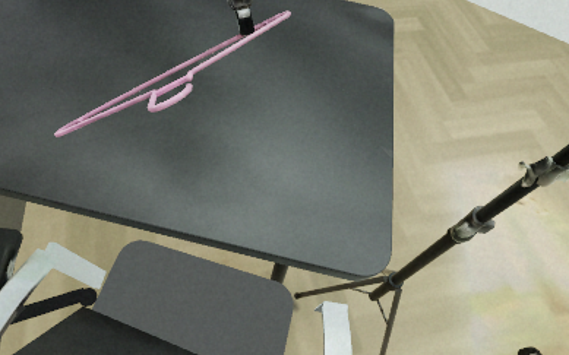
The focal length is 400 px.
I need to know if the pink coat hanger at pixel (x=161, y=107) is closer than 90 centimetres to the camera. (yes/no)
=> Yes.
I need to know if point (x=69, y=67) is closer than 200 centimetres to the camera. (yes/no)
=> Yes.
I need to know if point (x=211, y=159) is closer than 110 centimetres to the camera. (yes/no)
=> Yes.
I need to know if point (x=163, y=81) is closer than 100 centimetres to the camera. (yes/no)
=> Yes.
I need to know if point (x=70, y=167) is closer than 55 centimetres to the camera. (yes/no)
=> No.
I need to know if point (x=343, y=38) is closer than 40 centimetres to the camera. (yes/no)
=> No.
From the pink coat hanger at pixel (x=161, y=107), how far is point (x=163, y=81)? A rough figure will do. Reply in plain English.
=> The distance of the pink coat hanger at pixel (x=161, y=107) from point (x=163, y=81) is about 44 centimetres.
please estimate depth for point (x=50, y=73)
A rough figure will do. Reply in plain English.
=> The photo places point (x=50, y=73) at a depth of 77 centimetres.
